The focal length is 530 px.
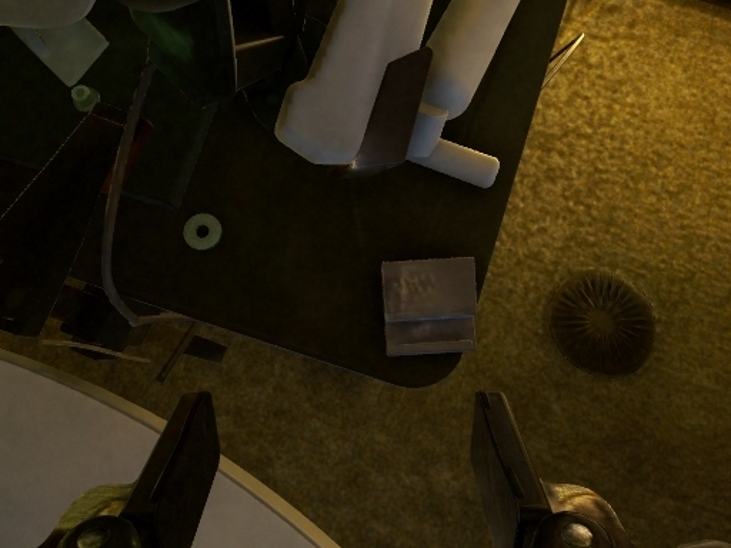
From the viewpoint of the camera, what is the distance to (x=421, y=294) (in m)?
0.244

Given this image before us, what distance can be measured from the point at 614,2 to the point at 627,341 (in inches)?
30.72

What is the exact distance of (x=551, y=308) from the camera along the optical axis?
1058 millimetres

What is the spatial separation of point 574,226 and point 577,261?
0.251ft

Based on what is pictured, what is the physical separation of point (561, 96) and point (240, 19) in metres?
1.091

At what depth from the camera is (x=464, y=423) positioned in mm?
1015

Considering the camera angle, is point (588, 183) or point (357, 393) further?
point (588, 183)

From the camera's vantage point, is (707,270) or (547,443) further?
(707,270)

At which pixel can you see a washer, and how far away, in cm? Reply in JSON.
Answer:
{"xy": [214, 233], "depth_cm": 26.5}

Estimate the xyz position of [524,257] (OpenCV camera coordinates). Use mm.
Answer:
(327, -34, 1084)

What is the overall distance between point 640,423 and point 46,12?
1.125 m

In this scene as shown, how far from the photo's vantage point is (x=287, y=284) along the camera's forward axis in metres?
0.263

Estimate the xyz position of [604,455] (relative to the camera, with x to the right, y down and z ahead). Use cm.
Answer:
(45.4, 34.5, 100.0)

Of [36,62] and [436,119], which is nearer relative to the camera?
[436,119]

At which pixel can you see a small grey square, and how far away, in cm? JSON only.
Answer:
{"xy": [447, 297], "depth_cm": 24.4}

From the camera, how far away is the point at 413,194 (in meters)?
0.273

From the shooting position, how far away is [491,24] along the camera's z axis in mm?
257

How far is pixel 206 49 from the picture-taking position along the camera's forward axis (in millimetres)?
160

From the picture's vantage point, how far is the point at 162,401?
102.8cm

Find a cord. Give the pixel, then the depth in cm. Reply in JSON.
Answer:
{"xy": [103, 267], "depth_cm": 23.6}
